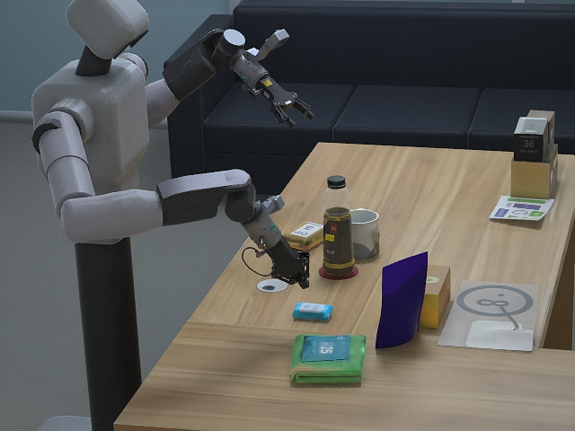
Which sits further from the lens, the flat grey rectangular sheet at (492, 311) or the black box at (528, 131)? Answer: The black box
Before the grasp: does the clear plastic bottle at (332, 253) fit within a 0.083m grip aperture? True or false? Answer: True
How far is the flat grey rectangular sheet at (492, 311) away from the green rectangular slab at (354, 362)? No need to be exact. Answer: 0.4m
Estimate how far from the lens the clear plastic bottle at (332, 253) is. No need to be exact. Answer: 3.7m
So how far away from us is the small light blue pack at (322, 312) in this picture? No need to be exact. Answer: 3.5m
